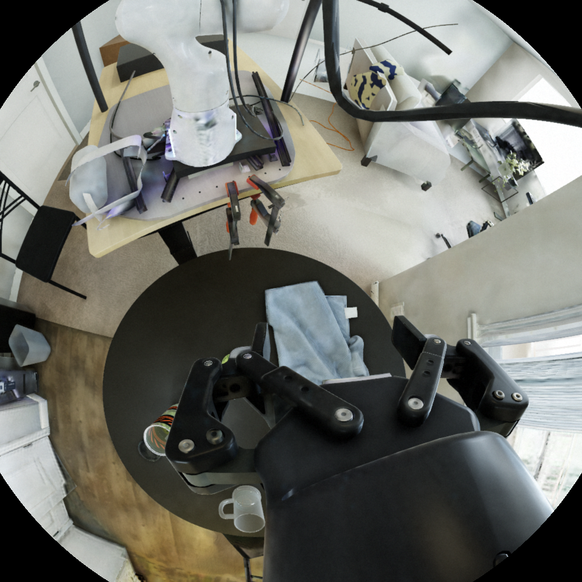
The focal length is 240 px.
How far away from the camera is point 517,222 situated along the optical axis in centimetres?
56.3

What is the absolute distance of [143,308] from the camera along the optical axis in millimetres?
623

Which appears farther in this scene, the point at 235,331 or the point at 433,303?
the point at 433,303

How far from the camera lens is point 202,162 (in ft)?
1.413

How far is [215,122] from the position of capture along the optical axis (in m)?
0.352

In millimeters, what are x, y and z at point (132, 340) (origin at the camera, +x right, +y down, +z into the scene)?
(-481, 149, 595)

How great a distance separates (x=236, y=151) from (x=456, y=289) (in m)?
1.016

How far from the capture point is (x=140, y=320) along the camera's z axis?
0.614 meters

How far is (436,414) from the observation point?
66 mm

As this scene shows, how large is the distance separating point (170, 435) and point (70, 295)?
189.1cm

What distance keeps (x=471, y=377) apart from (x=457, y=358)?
0.017 meters

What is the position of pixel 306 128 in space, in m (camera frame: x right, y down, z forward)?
(0.045, -0.490, 0.595)

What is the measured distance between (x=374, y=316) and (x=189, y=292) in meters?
0.610

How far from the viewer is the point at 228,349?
0.657 meters

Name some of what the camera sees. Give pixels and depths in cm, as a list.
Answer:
- clear mug [243,520]: 45.2 cm
- headset [89,170]: 32.7 cm
- chair [33,250]: 77.1 cm
- small bin [32,350]: 81.8 cm

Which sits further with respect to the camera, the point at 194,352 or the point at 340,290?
the point at 340,290

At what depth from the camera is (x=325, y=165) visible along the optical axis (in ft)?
1.871
